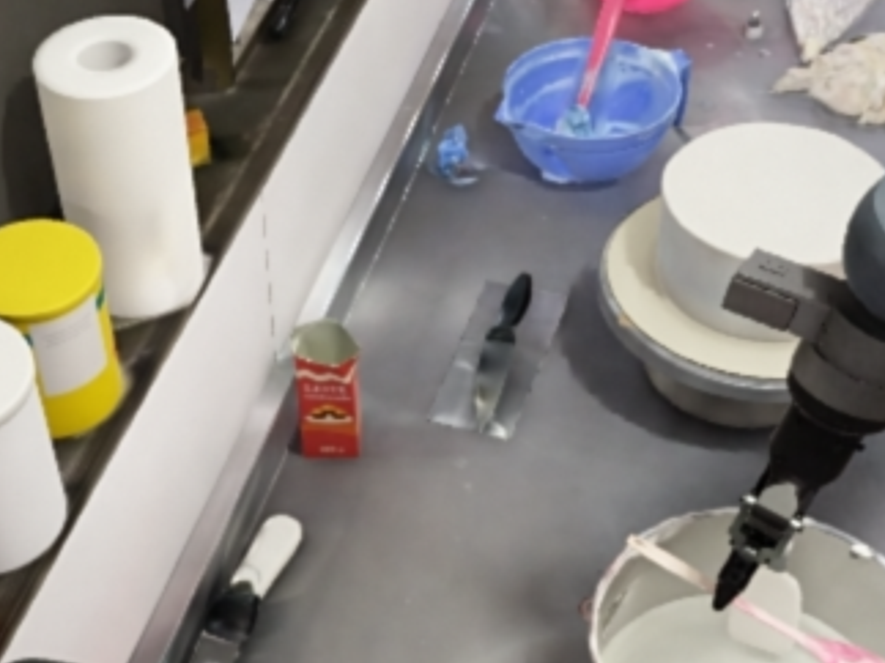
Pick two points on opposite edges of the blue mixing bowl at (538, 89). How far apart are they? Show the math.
Real size ≈ 22.3 cm
Edges: (504, 95), (682, 124)
Size in the image = sqrt((682 - 504)^2 + (124 - 95)^2) = 180 px
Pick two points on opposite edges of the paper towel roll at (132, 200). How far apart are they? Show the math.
Real size ≈ 22.5 cm
Edges: (96, 19), (155, 314)
Size in the image = sqrt((155 - 96)^2 + (314 - 19)^2) = 301 px
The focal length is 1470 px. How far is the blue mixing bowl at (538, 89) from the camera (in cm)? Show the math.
Depth = focal length * real size / size in the image = 1470 * 22.3 / 180 = 182.1 cm
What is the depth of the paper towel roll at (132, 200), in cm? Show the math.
Depth = focal length * real size / size in the image = 1470 * 22.5 / 301 = 109.9 cm
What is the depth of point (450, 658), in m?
1.277
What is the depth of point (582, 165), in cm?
163.7
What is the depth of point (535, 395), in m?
1.480
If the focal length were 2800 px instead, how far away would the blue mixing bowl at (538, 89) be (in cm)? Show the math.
Depth = focal length * real size / size in the image = 2800 * 22.3 / 180 = 346.9 cm
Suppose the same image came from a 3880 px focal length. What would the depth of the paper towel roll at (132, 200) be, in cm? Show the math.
Depth = focal length * real size / size in the image = 3880 * 22.5 / 301 = 290.0 cm
